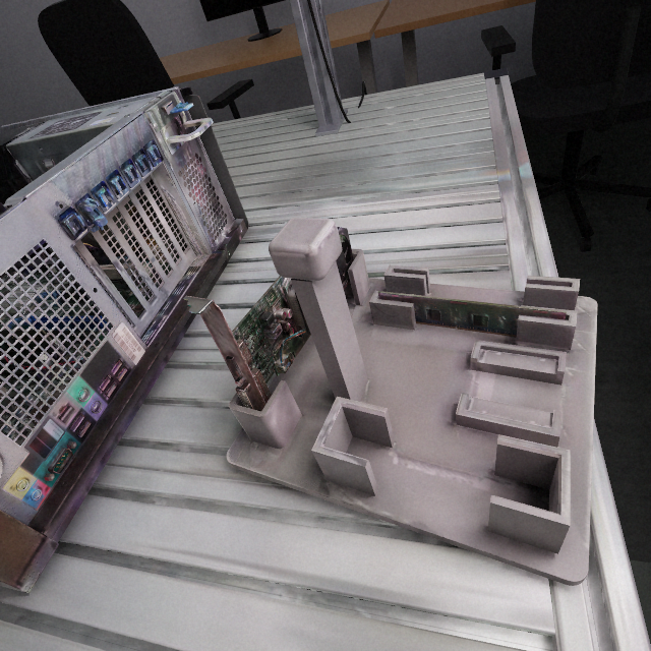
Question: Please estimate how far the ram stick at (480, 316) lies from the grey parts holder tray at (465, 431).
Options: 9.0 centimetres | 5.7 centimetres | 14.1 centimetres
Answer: 9.0 centimetres

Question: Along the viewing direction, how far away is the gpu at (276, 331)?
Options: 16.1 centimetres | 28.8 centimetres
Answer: 28.8 centimetres

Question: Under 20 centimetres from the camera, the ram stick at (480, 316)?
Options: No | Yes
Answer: No

